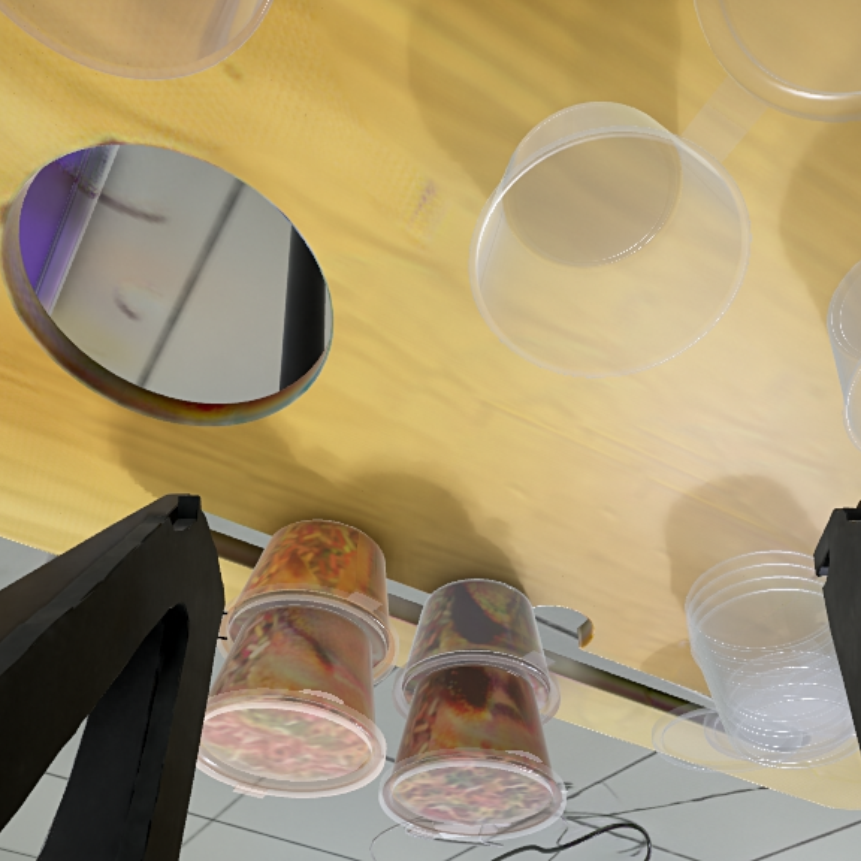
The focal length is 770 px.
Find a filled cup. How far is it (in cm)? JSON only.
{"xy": [281, 724], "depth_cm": 19.9}
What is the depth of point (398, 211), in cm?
17.3
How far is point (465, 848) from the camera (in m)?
1.007
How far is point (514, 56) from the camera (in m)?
0.151
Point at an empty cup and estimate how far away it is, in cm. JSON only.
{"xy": [597, 254], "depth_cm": 17.7}
